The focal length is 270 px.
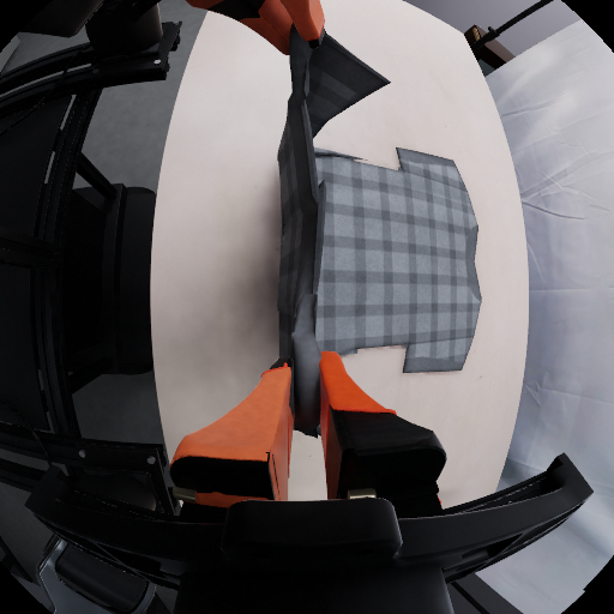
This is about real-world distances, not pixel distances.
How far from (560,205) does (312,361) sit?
28.62 inches

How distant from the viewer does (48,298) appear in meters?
0.235

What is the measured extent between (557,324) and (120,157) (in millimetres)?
1568

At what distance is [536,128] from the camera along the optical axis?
0.427 m

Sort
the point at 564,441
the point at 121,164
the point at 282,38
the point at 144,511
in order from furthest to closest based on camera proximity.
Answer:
the point at 121,164, the point at 564,441, the point at 282,38, the point at 144,511

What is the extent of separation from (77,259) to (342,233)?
62.8cm

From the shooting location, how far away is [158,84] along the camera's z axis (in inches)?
33.48

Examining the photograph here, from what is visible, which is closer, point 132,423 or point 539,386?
point 539,386

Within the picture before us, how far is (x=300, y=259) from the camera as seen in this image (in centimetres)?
15.8

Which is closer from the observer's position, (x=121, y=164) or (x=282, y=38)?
(x=282, y=38)

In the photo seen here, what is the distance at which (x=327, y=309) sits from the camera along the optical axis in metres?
0.310

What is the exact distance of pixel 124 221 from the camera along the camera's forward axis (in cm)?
70.8

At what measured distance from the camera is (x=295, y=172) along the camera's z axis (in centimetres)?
15.9

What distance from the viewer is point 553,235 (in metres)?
0.455

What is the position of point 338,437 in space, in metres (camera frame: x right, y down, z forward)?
(0.007, 0.030, 0.059)

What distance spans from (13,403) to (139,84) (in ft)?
4.559

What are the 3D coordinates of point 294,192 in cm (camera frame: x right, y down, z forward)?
(-0.8, -7.5, 16.9)
